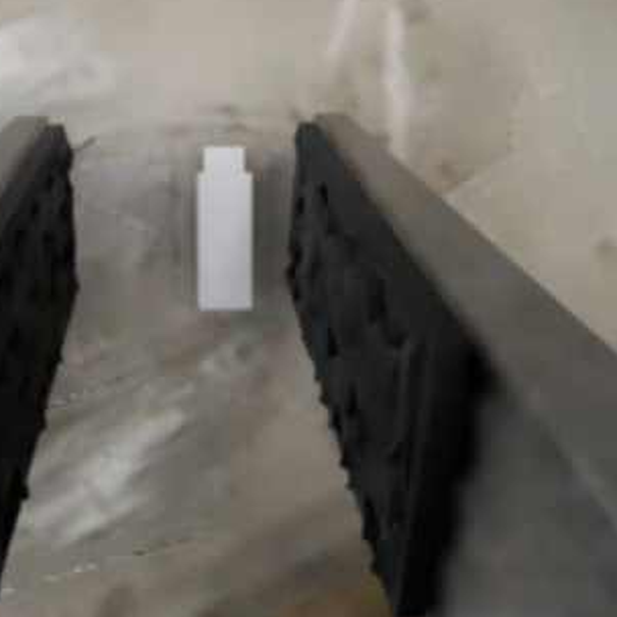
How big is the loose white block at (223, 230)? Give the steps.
Real span ≈ 2.2 cm
Opposite edges: (223, 147), (223, 309)
Span in pixels = 309 - 147 = 162 px
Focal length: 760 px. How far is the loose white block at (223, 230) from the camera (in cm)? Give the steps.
Depth = focal length × real span / span in pixels = 760 × 2.2 / 162 = 10.3 cm
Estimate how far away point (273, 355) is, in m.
0.116
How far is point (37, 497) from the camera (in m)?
0.118
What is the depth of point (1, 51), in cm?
10.9
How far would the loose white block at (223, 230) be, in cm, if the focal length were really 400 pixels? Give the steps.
Depth = focal length × real span / span in pixels = 400 × 2.2 / 162 = 5.4 cm
